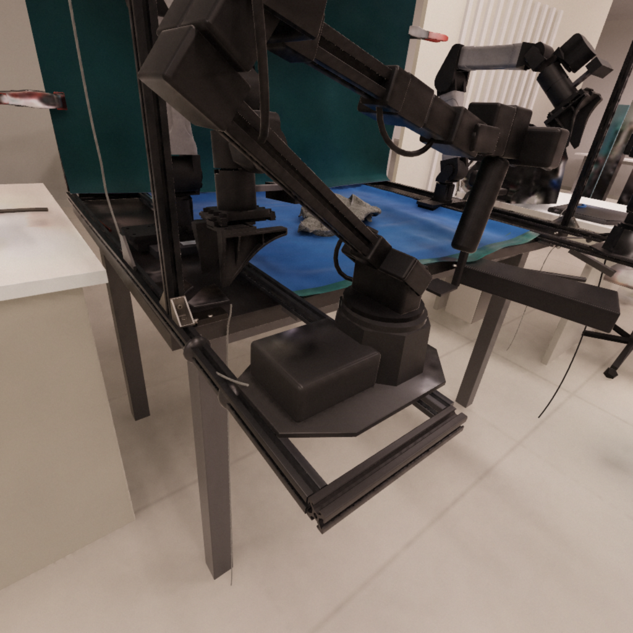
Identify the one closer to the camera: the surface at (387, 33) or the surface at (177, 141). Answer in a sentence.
Between the surface at (387, 33) and the surface at (177, 141), the one closer to the camera is the surface at (177, 141).
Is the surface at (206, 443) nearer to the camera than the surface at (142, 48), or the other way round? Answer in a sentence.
Comparing how far the surface at (142, 48) and the surface at (206, 443) are from the camera, the nearer is the surface at (142, 48).
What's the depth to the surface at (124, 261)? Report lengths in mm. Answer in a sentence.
The estimated depth of the surface at (124, 261) from the camera is 619 mm.
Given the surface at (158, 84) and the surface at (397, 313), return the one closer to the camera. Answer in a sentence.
From the camera's viewpoint, the closer of the surface at (158, 84) and the surface at (397, 313) is the surface at (158, 84).
